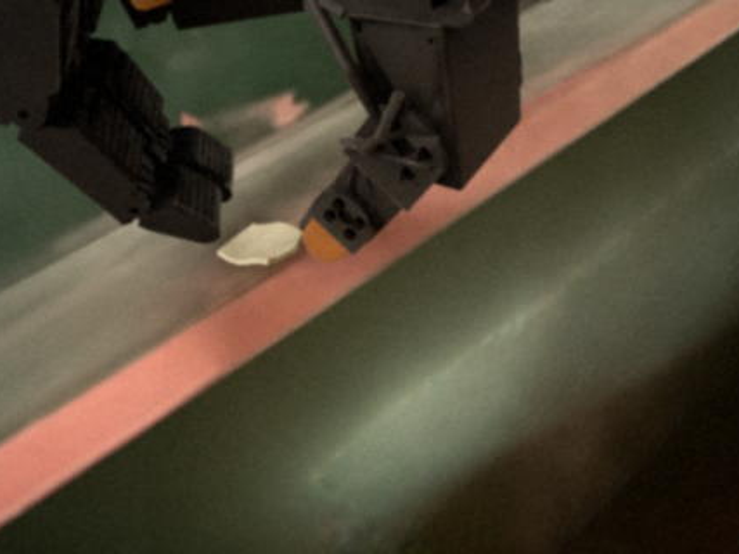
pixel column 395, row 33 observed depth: 13.1 cm
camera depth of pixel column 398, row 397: 46.9 cm
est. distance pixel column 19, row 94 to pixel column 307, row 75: 17.9 cm
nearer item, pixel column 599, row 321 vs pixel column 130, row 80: pixel column 130, row 80
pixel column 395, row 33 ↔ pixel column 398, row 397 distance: 36.7 cm
